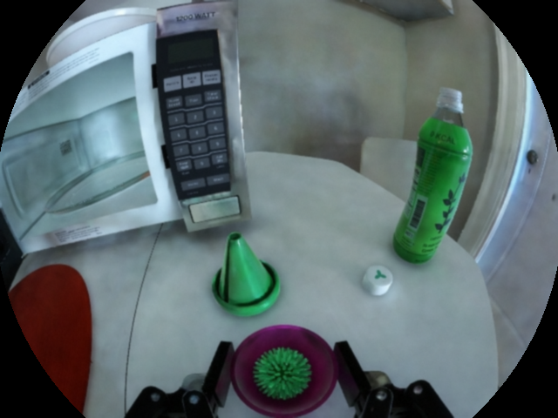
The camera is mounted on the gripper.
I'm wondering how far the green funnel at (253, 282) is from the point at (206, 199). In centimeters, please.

~11.9 centimeters

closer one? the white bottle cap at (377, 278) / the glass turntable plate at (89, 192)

the white bottle cap

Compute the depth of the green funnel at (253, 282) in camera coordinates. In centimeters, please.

~16.3 centimeters

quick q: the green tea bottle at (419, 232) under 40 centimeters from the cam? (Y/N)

Y

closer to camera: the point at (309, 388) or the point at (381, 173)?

the point at (309, 388)

